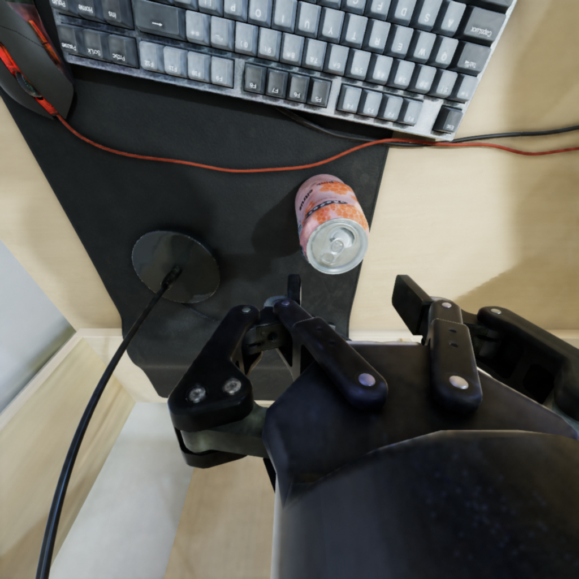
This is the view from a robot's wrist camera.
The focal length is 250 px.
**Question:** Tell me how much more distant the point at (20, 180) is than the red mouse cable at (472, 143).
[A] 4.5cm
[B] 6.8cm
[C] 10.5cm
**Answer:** A

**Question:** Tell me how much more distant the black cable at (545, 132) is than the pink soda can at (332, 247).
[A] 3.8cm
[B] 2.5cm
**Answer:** A

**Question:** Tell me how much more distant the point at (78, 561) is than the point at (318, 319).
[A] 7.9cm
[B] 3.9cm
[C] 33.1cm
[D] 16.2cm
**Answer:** C

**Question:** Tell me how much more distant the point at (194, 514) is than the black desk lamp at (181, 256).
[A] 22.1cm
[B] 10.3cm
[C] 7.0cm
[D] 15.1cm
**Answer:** B

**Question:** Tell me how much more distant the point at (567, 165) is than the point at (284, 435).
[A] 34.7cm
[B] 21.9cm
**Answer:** B

